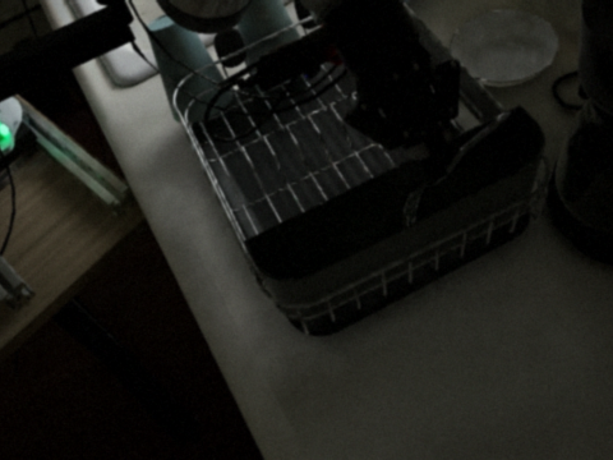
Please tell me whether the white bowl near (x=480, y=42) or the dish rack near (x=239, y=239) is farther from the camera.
the white bowl
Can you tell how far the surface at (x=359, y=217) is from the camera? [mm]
approx. 694mm
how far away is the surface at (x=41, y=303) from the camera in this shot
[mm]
approx. 938mm
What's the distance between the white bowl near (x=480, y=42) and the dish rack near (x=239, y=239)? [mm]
approx. 475mm
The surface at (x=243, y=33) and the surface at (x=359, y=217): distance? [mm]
approx. 339mm
